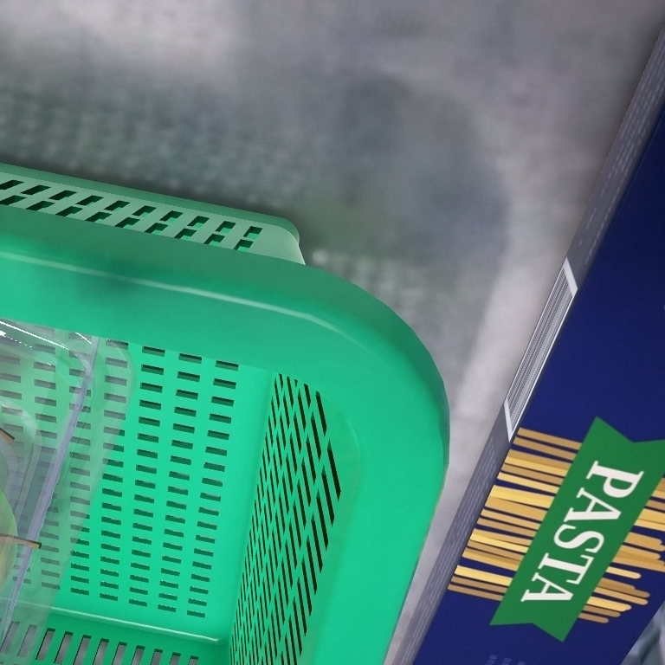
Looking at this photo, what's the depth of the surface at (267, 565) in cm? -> 23.5 centimetres
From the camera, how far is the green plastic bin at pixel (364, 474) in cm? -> 14.0 centimetres
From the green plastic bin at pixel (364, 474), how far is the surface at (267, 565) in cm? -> 10.8 centimetres
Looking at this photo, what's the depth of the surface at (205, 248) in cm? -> 12.9 centimetres
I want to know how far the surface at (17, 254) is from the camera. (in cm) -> 12.3 centimetres
